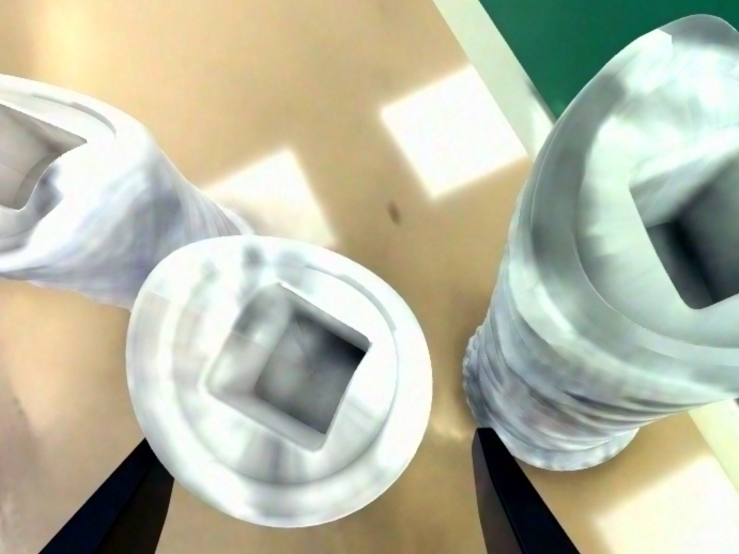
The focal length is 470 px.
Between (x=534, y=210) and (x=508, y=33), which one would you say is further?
(x=508, y=33)

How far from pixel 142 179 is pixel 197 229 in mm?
39

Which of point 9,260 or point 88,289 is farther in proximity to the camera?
point 88,289

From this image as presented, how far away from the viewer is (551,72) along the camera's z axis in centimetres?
26.0

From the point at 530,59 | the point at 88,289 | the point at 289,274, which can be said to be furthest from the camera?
the point at 530,59

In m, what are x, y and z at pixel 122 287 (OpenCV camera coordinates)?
(-0.077, 0.003, 0.145)

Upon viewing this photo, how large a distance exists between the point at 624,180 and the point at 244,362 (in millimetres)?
79

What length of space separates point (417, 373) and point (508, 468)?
34 millimetres

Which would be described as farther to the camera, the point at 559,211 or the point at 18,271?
the point at 18,271

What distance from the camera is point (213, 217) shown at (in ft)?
0.57

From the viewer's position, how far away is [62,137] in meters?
0.13

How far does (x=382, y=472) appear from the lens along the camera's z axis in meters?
0.08

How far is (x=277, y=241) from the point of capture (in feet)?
0.33

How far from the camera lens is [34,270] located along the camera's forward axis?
0.374ft

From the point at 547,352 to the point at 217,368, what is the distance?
0.201 ft

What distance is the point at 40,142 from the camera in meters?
0.14

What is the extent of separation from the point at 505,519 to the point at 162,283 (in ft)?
0.27

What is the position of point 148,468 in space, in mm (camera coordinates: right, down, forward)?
(-50, 43, 105)

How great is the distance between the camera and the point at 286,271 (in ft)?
0.32

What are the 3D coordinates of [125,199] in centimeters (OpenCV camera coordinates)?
(-6.2, -2.0, 11.8)

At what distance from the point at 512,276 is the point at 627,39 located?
0.26 meters

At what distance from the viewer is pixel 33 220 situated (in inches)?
4.29

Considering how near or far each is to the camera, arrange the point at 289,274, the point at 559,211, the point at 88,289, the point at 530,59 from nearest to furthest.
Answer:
the point at 559,211, the point at 289,274, the point at 88,289, the point at 530,59
